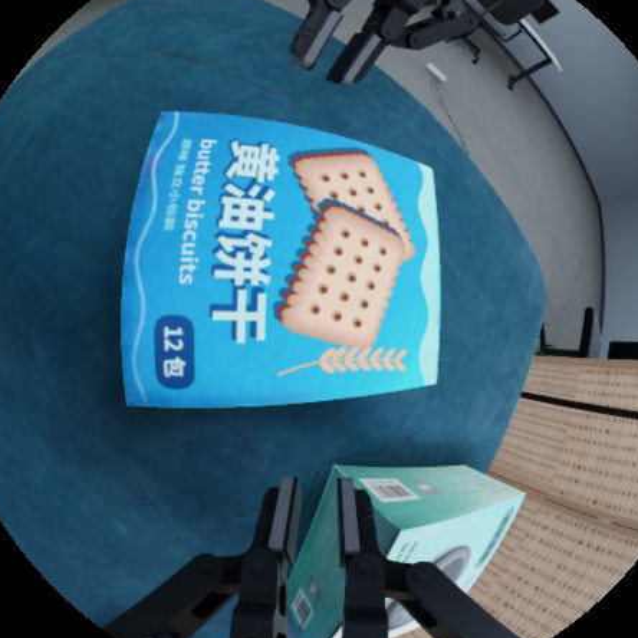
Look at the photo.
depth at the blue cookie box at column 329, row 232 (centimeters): 12.2
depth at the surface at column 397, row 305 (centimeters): 13.5
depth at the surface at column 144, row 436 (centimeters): 13.6
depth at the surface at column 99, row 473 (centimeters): 12.2
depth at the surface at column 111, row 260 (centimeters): 12.9
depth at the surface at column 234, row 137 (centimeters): 10.4
